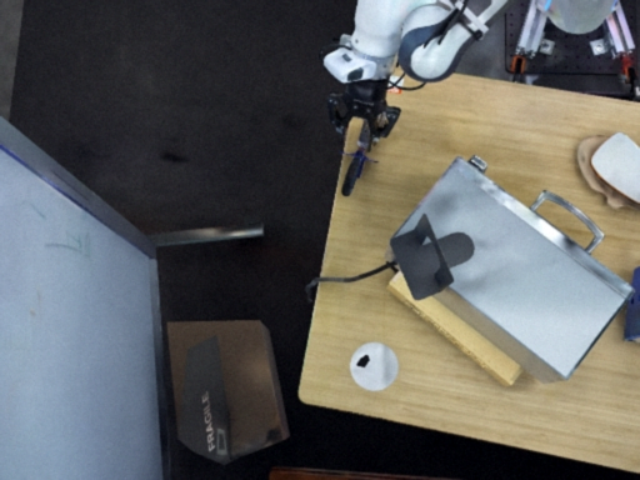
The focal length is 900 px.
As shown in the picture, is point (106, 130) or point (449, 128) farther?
point (106, 130)

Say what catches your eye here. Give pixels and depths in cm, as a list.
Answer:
- black bookend (429,278): 155.1 cm
- silver toaster oven (499,298): 154.6 cm

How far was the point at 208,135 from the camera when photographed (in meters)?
2.86

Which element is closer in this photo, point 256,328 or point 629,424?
point 629,424

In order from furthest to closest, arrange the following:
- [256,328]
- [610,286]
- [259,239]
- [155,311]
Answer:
[259,239] → [155,311] → [256,328] → [610,286]

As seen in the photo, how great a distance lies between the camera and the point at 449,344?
1777 millimetres

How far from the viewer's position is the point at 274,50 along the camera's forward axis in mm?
2906

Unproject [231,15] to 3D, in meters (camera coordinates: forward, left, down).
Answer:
(2.932, 0.287, -0.730)

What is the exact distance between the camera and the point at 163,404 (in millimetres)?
2531

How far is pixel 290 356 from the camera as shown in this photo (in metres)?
2.73

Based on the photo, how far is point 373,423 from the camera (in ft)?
8.82

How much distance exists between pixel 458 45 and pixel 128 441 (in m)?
1.25

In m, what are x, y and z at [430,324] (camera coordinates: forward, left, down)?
(1.776, -0.218, 0.166)

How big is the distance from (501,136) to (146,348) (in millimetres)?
1157

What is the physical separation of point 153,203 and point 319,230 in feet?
1.74

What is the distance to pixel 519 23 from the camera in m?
2.12

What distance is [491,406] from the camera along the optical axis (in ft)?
5.74

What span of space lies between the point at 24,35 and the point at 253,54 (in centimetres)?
75.1
